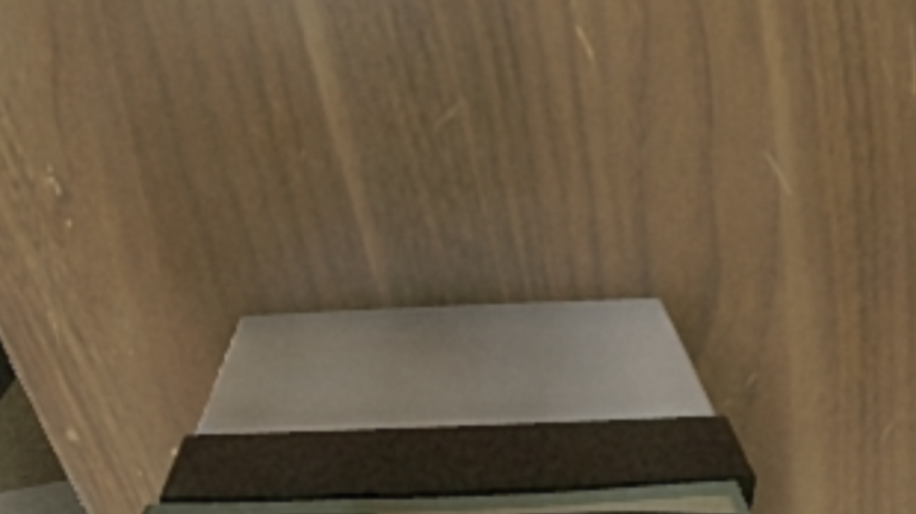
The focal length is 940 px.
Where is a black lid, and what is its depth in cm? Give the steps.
Pixel: (391, 471)
Edges: (174, 456), (750, 462)
Span in pixels = √((750 − 174)² + (462 − 456)²) = 576 px
Real span ≈ 11.3 cm
Depth = focal length × real span ÷ span in pixels = 940 × 11.3 ÷ 576 = 18.4 cm
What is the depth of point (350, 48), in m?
0.206
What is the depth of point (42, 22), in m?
0.201
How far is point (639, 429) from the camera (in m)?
0.182
